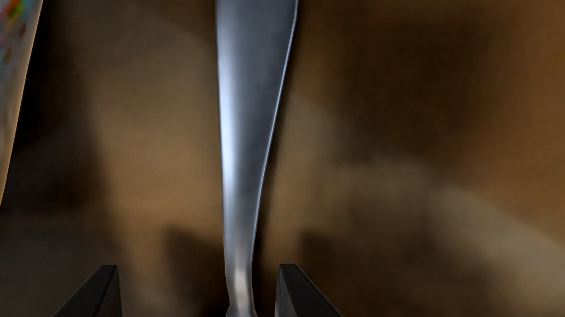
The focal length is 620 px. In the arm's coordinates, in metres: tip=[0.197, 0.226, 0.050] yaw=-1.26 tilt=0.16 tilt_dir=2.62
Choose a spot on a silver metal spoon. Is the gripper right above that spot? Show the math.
Silver metal spoon: at (252, 101)
Going straight down, the gripper lands at: (214, 194)
Error right in the image ~ 0.007 m
Error up in the image ~ 0.028 m
Image right, in the arm's axes = (cos(yaw), sin(yaw)) = (cos(-1.26), sin(-1.26)) = (0.306, -0.952)
Image up, in the arm's axes = (-sin(yaw), cos(yaw)) = (0.952, 0.306)
Move = error right * image right + error up * image up = 0.007 * (0.306, -0.952) + 0.028 * (0.952, 0.306) = (0.029, 0.002) m
Goal = tip + move = (0.197, 0.226) + (0.029, 0.002) = (0.226, 0.228) m
Distance to move = sqrt(0.029**2 + 0.002**2) = 0.029 m
Lined up (within 0.02 m)? 0.029 >= 0.02, so no
